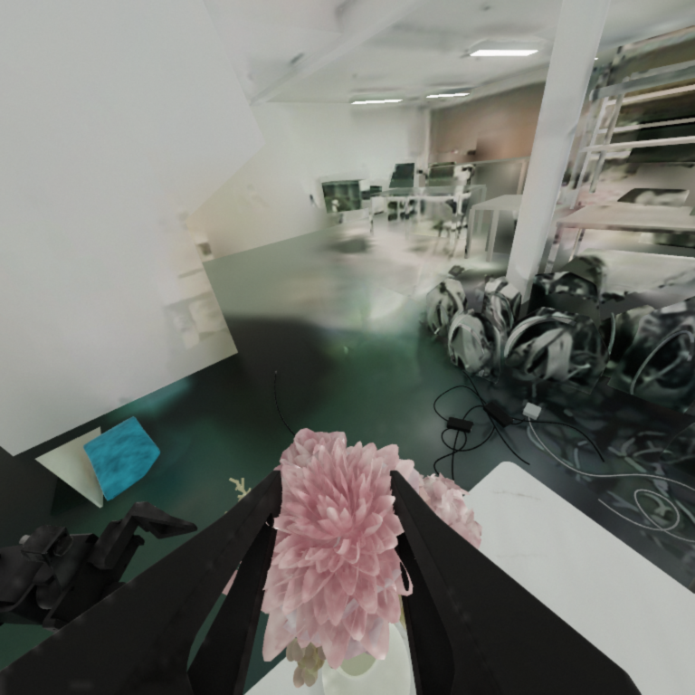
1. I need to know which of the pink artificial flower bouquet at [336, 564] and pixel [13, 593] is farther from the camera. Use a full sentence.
Comparing the pink artificial flower bouquet at [336, 564] with pixel [13, 593], the object at greater depth is pixel [13, 593].
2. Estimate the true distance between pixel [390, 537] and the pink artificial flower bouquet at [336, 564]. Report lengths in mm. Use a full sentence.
Measured in 3D, the distance from pixel [390, 537] to the pink artificial flower bouquet at [336, 564] is 20 mm.
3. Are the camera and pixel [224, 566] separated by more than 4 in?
No.
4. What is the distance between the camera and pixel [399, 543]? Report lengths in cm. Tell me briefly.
Pixel [399, 543] appears at a camera distance of 9.3 cm.
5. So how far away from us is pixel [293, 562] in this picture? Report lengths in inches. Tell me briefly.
The camera is separated from pixel [293, 562] by 3.6 in.
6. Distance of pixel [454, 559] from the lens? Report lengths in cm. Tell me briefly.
The distance between the lens and pixel [454, 559] is 5.9 cm.
